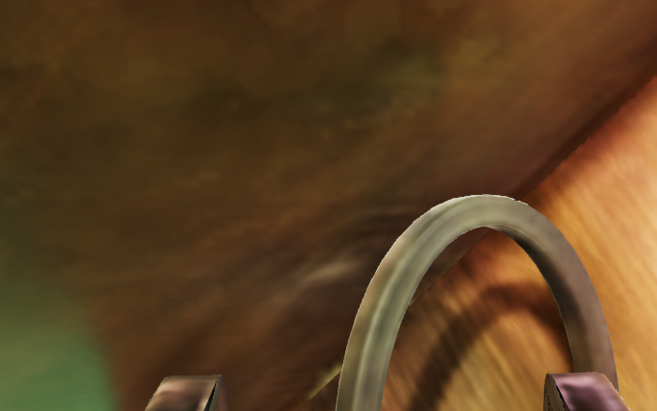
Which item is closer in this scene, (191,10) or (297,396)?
(191,10)

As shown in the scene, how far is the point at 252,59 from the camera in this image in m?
0.086

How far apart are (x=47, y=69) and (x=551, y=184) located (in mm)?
80

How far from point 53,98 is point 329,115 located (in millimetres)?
32

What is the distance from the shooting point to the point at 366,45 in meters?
0.092

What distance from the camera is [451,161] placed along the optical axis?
0.399 ft

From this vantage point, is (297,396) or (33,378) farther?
(297,396)

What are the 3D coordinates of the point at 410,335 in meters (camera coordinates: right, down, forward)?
(0.014, 0.022, 0.151)

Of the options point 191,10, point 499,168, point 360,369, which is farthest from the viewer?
point 499,168

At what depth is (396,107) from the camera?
0.104m

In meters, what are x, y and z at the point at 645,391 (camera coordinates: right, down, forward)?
(0.043, 0.025, 0.121)

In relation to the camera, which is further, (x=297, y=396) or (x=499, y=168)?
(x=297, y=396)

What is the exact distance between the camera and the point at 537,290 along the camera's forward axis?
13.3cm

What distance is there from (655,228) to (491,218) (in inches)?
1.04

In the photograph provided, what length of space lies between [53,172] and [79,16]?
2.0 cm

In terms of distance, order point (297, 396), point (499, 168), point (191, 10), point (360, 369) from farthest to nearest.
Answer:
point (297, 396)
point (499, 168)
point (360, 369)
point (191, 10)

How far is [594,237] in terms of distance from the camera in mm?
127

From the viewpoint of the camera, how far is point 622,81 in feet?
0.407

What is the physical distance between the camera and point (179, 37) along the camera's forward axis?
0.261 feet

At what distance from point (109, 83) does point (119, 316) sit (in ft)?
0.149

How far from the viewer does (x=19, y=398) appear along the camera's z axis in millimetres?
125

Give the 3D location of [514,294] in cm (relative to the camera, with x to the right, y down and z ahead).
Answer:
(2.9, 1.4, 13.6)

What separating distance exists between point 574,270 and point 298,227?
0.121 feet
